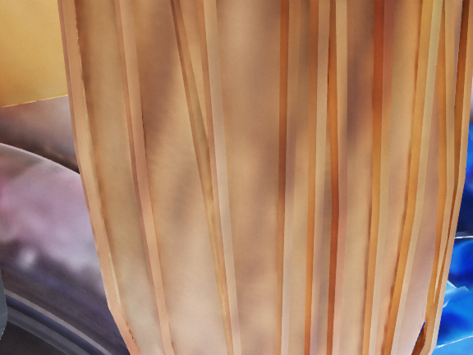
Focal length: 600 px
Q1. Measure the sideways offset of the point at (30, 125) from the jaws.
1: right 12.8cm 2: left 12.8cm
A1. 2

Q2. What's the approach-axis offset to the point at (30, 125) from the fingertips?
1: 93.7cm 2: 21.8cm 3: 57.6cm 4: 35.4cm
A2. 2

